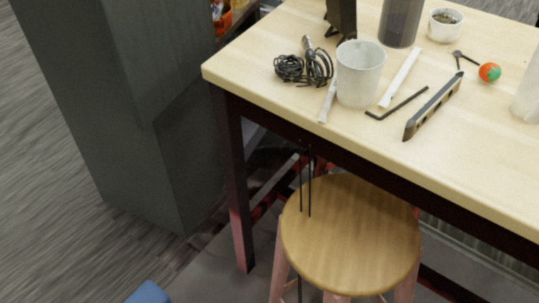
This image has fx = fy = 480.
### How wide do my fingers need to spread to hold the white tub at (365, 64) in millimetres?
89

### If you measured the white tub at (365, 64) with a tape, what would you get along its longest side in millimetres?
146

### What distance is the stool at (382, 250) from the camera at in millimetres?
1109

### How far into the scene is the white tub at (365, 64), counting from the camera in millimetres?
1020

